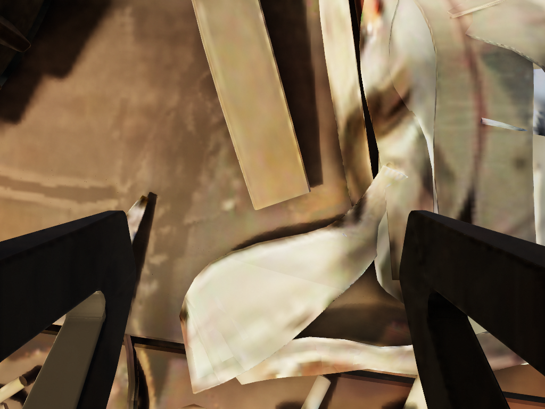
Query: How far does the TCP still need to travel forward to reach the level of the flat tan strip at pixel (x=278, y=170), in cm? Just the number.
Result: 7
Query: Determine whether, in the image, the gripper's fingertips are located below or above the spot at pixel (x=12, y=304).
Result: Above
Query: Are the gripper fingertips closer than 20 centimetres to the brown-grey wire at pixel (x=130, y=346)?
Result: Yes
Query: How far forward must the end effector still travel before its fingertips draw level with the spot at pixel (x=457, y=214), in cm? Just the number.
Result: 5
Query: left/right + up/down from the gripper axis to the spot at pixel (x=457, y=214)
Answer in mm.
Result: right 54, then down 21
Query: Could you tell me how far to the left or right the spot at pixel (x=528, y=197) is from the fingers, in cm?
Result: right 7
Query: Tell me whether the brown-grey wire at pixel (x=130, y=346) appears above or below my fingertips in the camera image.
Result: Below
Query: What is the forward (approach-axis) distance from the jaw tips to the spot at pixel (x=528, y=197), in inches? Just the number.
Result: 2
